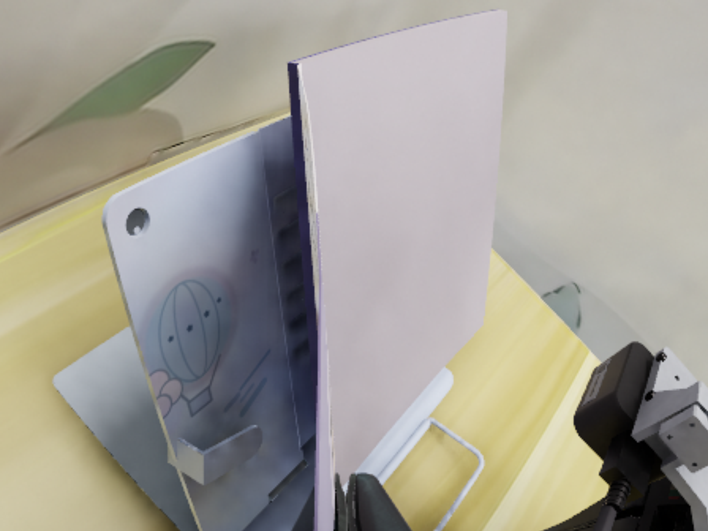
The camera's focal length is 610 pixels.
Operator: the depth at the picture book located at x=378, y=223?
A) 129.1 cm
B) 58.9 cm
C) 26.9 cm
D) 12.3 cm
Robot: C) 26.9 cm
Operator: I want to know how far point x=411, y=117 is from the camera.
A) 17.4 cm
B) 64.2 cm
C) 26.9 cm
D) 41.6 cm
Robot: C) 26.9 cm
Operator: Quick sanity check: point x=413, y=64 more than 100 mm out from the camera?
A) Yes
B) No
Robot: A) Yes
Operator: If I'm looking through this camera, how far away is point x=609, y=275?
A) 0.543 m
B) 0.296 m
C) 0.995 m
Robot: A) 0.543 m
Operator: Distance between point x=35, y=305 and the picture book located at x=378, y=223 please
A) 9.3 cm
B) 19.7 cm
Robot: B) 19.7 cm
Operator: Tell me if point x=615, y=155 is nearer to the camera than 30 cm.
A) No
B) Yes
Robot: A) No
